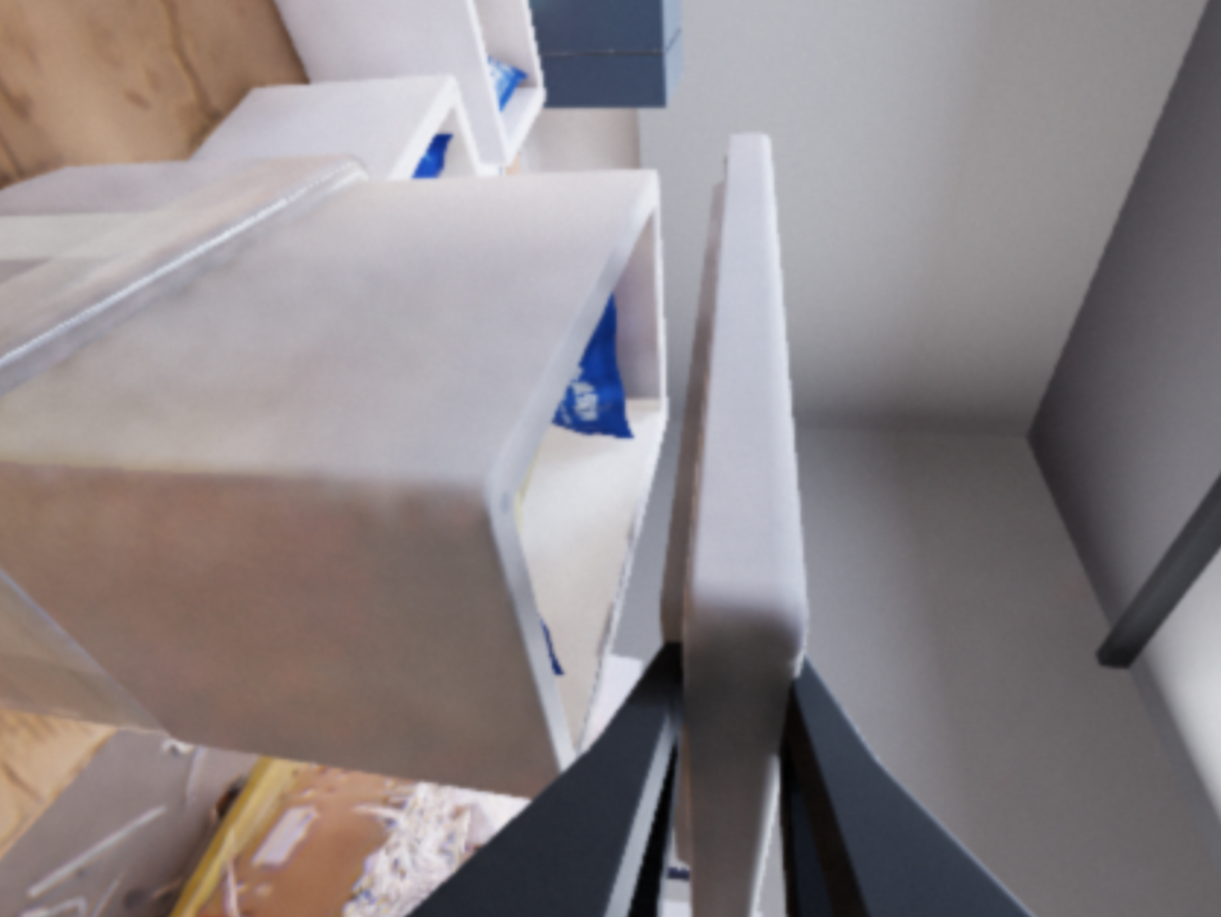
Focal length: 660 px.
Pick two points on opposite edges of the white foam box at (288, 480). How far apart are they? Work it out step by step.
Real size ~ 20.6 cm
Edge pixels: (279, 231), (299, 761)
Apparent size = sqrt((299 - 279)**2 + (761 - 231)**2) = 530 px
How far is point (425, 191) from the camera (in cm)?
31.3
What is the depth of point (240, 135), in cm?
44.4
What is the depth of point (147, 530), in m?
0.16
